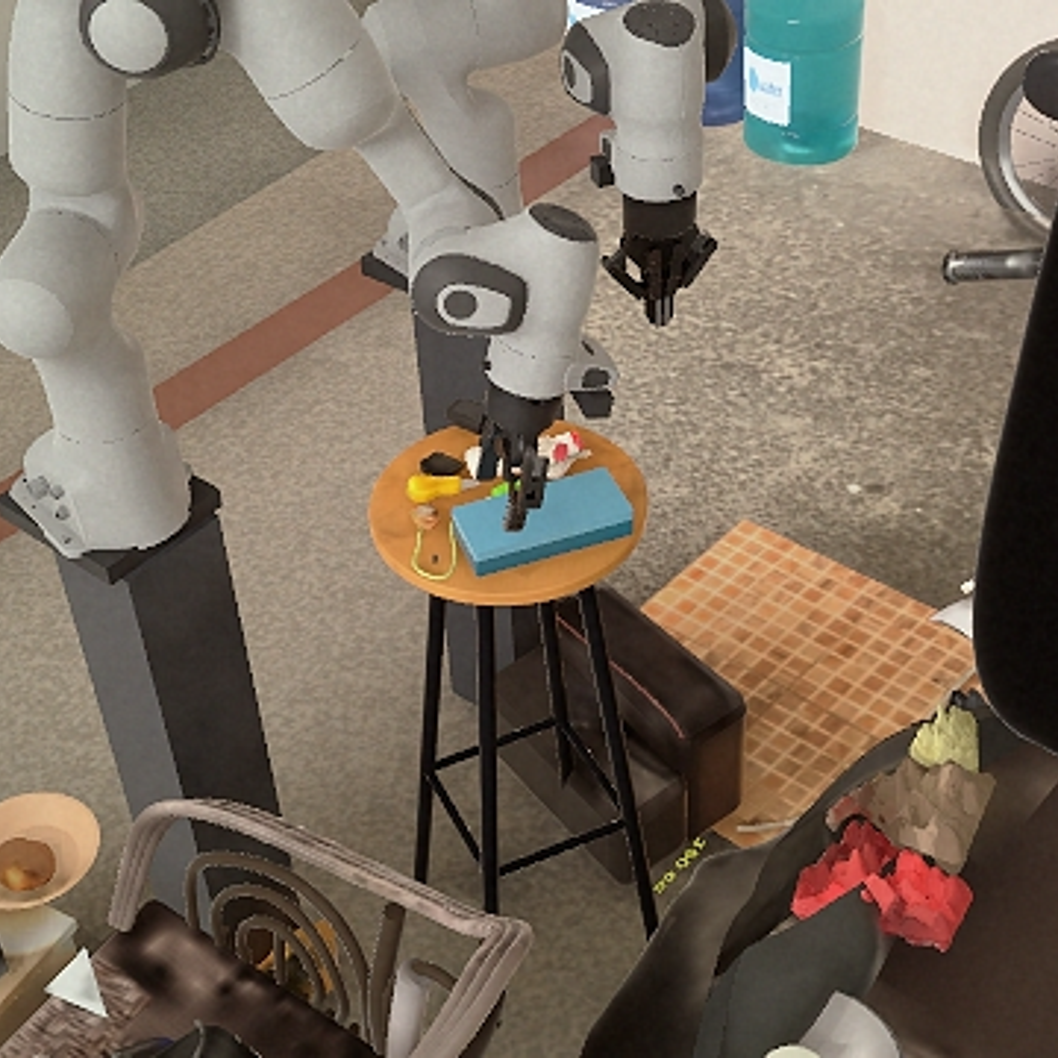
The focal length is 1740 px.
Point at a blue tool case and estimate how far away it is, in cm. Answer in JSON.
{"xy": [568, 521], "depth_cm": 185.8}
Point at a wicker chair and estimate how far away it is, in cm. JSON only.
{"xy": [160, 971], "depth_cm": 202.8}
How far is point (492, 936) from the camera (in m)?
1.524
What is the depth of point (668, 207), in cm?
175.0
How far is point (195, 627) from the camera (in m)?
2.032
